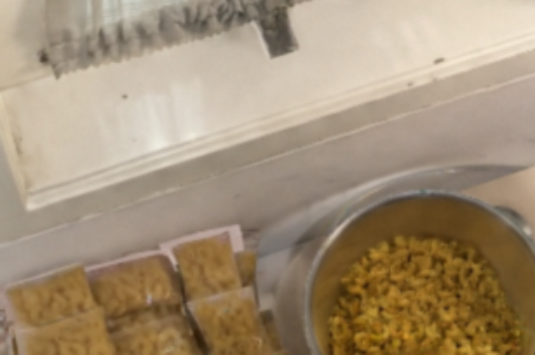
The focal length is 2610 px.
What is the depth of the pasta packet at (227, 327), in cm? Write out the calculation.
Physical size ~ 4.9 cm
Endpoints: (204, 335), (261, 318)
Size in pixels = sqrt((261 - 204)**2 + (335 - 318)**2) = 59 px
Distance = focal length * physical size / size in pixels = 2610 * 4.9 / 59 = 216.8 cm
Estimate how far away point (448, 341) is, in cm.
224.4
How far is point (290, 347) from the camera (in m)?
2.283
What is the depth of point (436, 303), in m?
2.264
